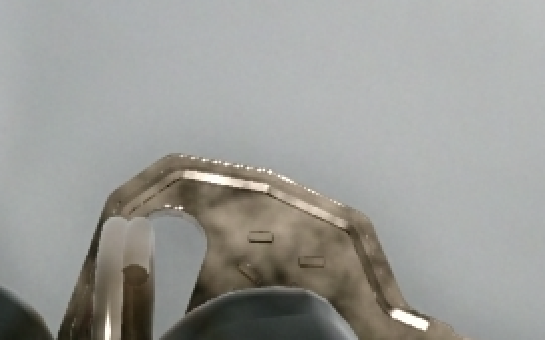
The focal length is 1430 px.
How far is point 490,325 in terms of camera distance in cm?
13.0

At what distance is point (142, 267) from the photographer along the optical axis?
0.074 meters

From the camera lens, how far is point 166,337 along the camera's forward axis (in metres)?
0.077

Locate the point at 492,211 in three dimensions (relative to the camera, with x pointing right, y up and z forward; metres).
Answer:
(0.020, -0.004, 0.133)

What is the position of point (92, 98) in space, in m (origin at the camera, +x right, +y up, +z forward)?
(-0.017, 0.007, 0.135)

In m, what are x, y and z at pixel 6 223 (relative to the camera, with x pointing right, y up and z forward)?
(-0.024, -0.005, 0.131)

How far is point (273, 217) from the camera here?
0.091 m

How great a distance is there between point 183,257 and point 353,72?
0.96 inches

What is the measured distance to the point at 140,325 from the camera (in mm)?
90

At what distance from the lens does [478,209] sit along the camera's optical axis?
0.437 ft

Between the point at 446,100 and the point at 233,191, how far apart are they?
0.050m

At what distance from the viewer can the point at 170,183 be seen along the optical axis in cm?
9.1

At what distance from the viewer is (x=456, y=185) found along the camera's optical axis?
134 mm

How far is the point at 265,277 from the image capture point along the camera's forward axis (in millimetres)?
90

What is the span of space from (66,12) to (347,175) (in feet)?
0.103

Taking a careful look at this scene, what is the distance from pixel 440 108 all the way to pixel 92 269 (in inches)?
2.20
